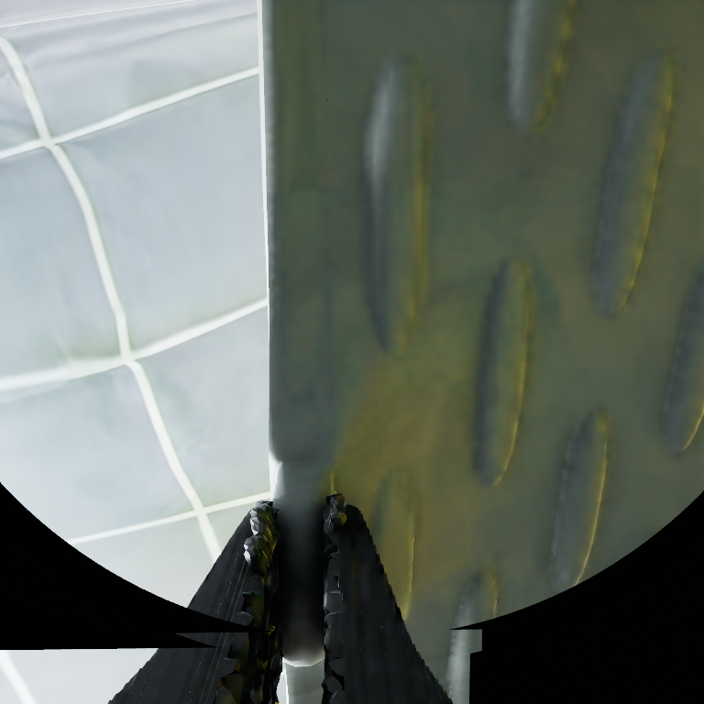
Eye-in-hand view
How far is the point at 185,219 away from the point at 6,429? Give it in cm. Just the number. 19.1
Is the point at 519,70 or the point at 67,282 the nearer one? point at 519,70
what's the real distance the point at 67,282 to the point at 270,682
Give it in cm. Just the number. 48.4
Would you say the point at 533,209 is behind the point at 270,682, depth-wise, from the camera's view? (Y/N) Y
Where along the depth axis is the point at 321,316, counting from the camera? Give it in cm. Just the number. 11.7
How far back from the lens is the point at 185,219? Give it in cm. Just the number. 56.6
How far do you reckon the point at 519,70 is from the point at 533,209? Give it in cm. Just the number. 2.2
